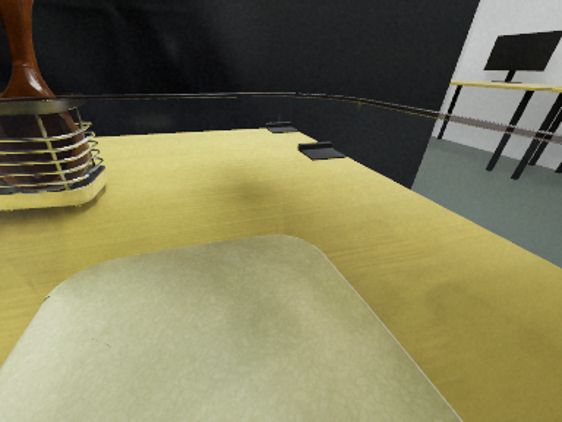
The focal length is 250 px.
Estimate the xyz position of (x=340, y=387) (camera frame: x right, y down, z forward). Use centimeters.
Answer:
(1.9, 5.9, 8.4)

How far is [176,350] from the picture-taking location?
8.9 centimetres

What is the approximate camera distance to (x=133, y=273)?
121 mm

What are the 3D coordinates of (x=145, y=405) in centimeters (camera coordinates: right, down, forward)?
(-4.3, 6.1, 7.3)

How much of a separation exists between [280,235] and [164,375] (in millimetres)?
97

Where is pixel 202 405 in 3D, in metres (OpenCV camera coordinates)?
(-0.025, 0.061, 0.075)

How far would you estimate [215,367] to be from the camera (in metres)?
0.085

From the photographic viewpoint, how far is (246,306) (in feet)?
0.357

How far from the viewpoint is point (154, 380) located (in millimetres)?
79

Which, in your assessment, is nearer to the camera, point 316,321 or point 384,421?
point 384,421

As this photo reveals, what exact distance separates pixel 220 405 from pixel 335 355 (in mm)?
44

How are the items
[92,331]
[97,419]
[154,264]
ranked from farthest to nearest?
[154,264] → [92,331] → [97,419]

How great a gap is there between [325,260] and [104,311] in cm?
11.1

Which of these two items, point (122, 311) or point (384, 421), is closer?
point (384, 421)

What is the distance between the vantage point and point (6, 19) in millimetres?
199

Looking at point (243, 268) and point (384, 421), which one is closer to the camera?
point (384, 421)

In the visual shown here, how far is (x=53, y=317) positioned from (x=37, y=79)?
0.245 meters

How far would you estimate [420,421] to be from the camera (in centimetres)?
7.9

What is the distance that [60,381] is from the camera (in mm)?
75

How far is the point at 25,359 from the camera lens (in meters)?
0.080

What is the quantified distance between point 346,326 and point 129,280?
0.342 ft

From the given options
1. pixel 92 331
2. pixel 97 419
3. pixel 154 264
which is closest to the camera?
pixel 97 419
